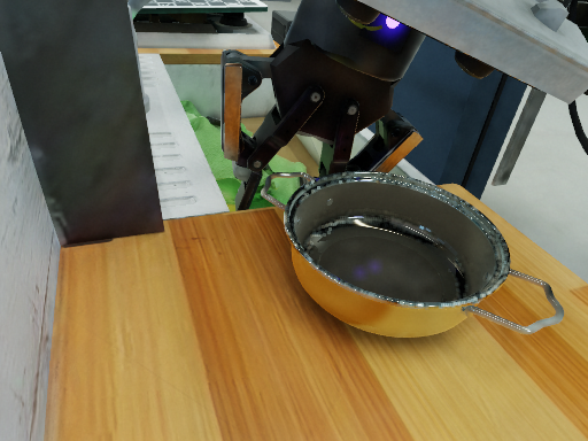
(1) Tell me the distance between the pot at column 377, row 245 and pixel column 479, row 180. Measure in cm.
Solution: 95.4 cm
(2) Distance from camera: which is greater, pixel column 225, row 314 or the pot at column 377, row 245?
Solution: the pot at column 377, row 245
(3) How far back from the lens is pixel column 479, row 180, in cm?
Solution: 107.6 cm
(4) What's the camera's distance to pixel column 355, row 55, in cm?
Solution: 22.6 cm
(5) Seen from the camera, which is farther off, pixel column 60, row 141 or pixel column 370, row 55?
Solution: pixel column 370, row 55
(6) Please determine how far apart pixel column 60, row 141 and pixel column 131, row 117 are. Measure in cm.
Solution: 3.0 cm
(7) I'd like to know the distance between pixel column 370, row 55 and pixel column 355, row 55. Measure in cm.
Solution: 0.8 cm
